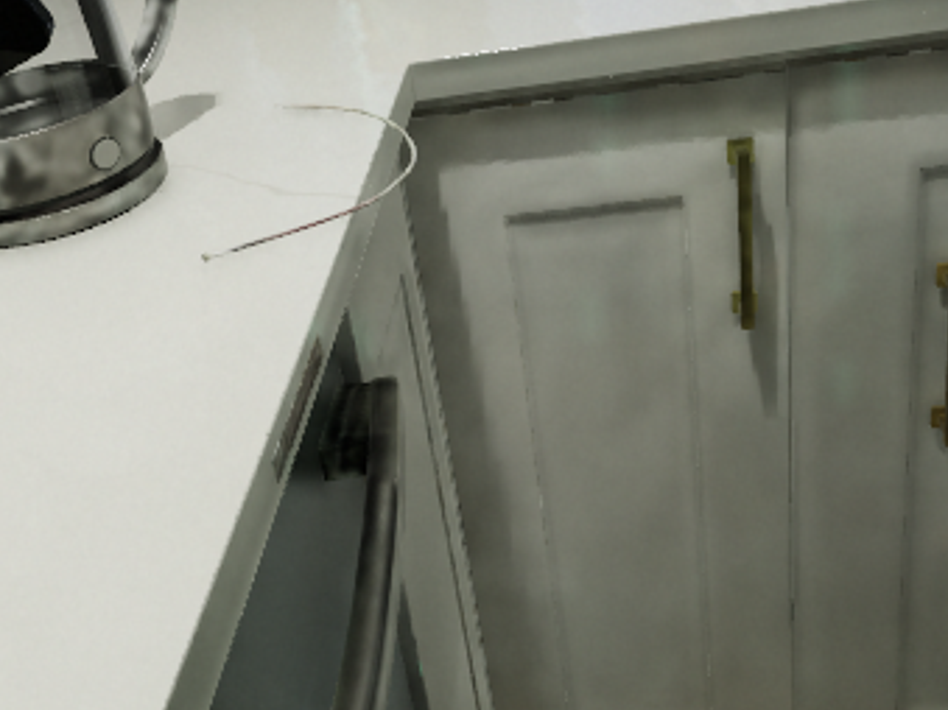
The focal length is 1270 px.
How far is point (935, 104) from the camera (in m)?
0.906
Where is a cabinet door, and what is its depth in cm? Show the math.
Position in the image: (633, 507)
Endpoints: (444, 428), (788, 421)
Size in pixels = sqrt((788 - 444)^2 + (428 - 421)^2) = 344 px
Actual size: about 28.7 cm
Depth = focal length * actual size / size in pixels = 1270 * 28.7 / 344 = 106.0 cm
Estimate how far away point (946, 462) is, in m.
1.061
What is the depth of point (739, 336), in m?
1.026
